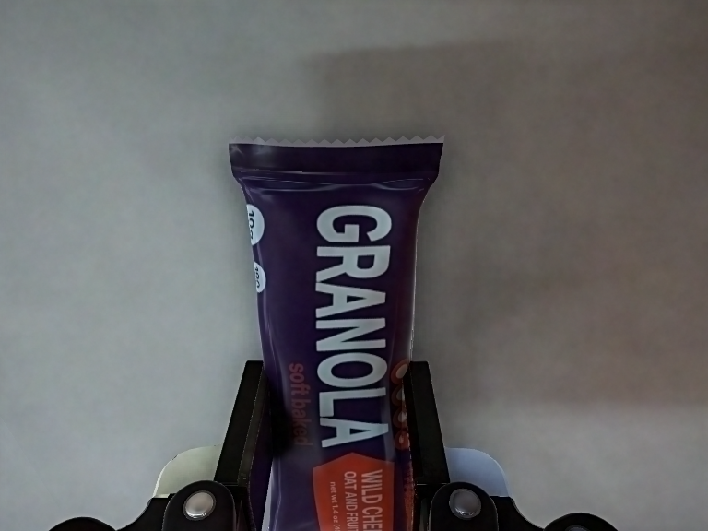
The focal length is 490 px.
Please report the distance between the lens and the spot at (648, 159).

13.7 cm

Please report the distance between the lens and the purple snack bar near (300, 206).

10.9 cm

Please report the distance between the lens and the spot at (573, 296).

14.7 cm

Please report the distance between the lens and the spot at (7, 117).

13.2 cm

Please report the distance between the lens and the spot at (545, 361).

15.3 cm

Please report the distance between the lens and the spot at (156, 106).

13.2 cm

